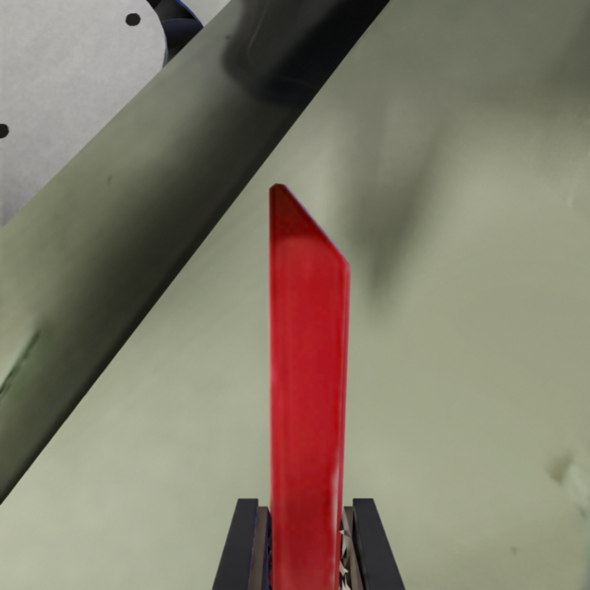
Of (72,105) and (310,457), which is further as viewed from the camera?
(72,105)

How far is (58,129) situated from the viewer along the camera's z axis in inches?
18.36

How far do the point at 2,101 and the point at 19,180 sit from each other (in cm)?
7.0

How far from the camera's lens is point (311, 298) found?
0.409ft

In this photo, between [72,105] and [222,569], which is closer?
[222,569]

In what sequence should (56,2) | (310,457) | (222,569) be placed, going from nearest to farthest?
(222,569), (310,457), (56,2)

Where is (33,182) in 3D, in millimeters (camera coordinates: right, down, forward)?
(-202, -87, 457)

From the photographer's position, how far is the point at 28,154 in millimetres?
462

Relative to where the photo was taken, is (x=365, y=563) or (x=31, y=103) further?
(x=31, y=103)

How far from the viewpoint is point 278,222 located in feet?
0.42

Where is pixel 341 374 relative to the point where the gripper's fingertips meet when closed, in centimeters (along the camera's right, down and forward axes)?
(0.7, -3.7, 0.2)

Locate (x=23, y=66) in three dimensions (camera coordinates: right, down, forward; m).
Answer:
(-0.220, -0.185, 0.479)

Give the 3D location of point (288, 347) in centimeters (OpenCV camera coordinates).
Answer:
(-0.1, 1.1, 12.3)

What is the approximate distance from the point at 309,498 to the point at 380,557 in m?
0.02

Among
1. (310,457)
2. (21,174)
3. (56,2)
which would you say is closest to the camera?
(310,457)

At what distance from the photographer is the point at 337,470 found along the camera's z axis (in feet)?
0.38

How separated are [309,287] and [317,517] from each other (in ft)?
0.15

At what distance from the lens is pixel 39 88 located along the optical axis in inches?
18.67

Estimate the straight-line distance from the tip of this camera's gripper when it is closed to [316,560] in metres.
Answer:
0.008

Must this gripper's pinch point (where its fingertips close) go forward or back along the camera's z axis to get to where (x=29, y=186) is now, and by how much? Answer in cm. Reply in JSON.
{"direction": "forward", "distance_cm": 33.6}

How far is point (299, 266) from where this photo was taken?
0.415 feet

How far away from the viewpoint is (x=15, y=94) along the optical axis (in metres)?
0.47

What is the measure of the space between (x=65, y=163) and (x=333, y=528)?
0.42 m

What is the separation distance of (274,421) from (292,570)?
2.8 cm

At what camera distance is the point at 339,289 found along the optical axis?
0.12 m
